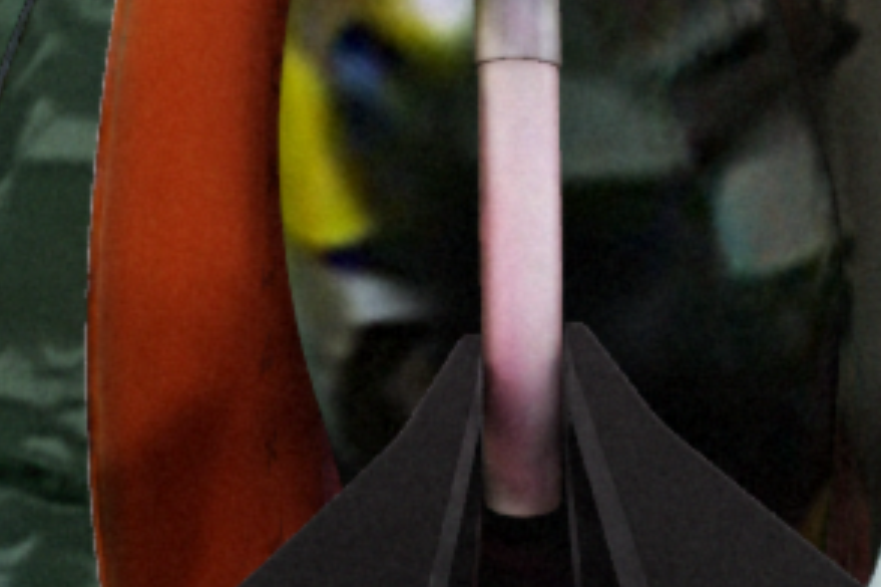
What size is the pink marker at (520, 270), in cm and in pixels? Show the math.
True size: about 6.7 cm
Edge pixels: (517, 60), (525, 517)
Apparent size = sqrt((525 - 517)^2 + (517 - 60)^2) = 457 px
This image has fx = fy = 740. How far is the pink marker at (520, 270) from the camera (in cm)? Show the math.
Depth = focal length * true size / apparent size = 740 * 6.7 / 457 = 10.8 cm
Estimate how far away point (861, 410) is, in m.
0.144
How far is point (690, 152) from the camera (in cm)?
13.9
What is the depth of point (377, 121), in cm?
13.1
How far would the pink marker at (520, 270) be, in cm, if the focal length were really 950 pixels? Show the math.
Depth = focal length * true size / apparent size = 950 * 6.7 / 457 = 13.9 cm
